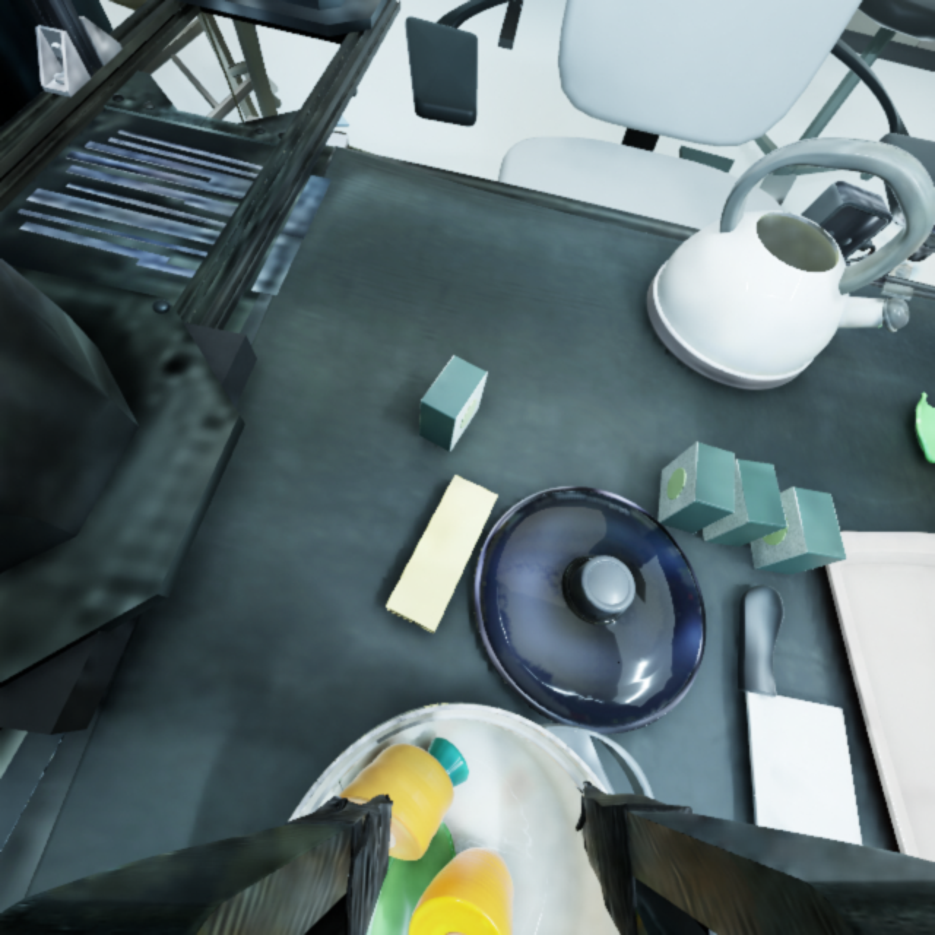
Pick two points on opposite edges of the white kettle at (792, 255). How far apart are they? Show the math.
True span ≈ 11.5 cm
Edges: (750, 166), (832, 337)
Apparent span = sqrt((832 - 750)^2 + (337 - 166)^2) = 190 px
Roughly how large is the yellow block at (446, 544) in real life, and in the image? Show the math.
True span ≈ 7.6 cm
Edges: (409, 620), (476, 485)
Apparent span = sqrt((476 - 409)^2 + (620 - 485)^2) = 151 px
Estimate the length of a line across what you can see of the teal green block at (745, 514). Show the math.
True span ≈ 4.7 cm
Edges: (742, 544), (753, 461)
Apparent span = sqrt((753 - 742)^2 + (544 - 461)^2) = 84 px
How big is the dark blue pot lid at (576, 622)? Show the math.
True span ≈ 11.8 cm
Edges: (510, 689), (668, 531)
Apparent span = sqrt((668 - 510)^2 + (689 - 531)^2) = 223 px
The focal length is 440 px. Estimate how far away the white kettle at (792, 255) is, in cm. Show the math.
Distance = focal length * true span / apparent span = 440 * 11.5 / 190 = 26.6 cm
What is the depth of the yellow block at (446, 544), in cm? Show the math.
Distance = focal length * true span / apparent span = 440 * 7.6 / 151 = 22.1 cm
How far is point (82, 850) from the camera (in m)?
0.168
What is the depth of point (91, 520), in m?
0.181
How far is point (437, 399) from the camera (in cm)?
22.9
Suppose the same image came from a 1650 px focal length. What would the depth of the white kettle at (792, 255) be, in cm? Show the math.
Distance = focal length * true span / apparent span = 1650 * 11.5 / 190 = 99.9 cm
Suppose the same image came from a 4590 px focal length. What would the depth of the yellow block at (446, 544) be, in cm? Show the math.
Distance = focal length * true span / apparent span = 4590 * 7.6 / 151 = 231.0 cm
